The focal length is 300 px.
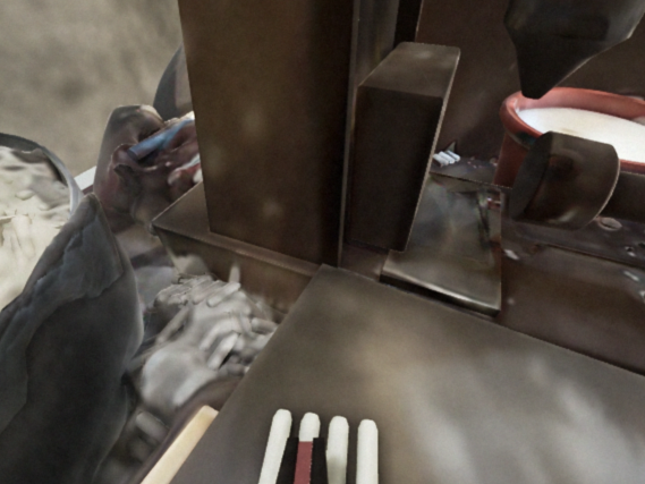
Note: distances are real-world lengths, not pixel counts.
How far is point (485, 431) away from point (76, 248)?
0.697 feet

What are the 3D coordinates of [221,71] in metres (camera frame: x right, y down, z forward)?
(-0.048, -0.082, 0.148)

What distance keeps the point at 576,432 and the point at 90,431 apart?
0.239m

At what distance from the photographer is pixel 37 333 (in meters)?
0.134

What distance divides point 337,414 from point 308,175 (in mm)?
123

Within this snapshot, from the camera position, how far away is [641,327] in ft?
0.600

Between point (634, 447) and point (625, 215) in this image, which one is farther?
point (625, 215)

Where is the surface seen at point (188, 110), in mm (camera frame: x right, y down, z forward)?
(-202, -199, 466)

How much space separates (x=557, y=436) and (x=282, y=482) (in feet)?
0.425

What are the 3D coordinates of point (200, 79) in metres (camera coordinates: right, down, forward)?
(-0.062, -0.082, 0.156)

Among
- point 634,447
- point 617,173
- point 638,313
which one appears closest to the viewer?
point 634,447

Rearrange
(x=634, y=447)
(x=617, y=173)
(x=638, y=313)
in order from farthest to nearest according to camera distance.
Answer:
(x=638, y=313) → (x=617, y=173) → (x=634, y=447)

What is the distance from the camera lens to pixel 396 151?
0.167m

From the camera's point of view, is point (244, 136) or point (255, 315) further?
point (255, 315)

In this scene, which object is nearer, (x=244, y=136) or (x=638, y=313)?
(x=244, y=136)

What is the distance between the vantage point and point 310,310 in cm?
18.8

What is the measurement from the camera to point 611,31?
0.125 metres

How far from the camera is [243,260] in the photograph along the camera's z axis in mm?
237

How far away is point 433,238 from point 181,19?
0.648ft

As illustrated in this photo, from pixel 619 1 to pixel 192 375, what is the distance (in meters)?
0.268

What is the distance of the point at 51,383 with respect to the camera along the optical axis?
0.458 ft

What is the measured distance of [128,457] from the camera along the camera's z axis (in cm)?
16.5

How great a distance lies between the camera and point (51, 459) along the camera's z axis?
0.138 meters
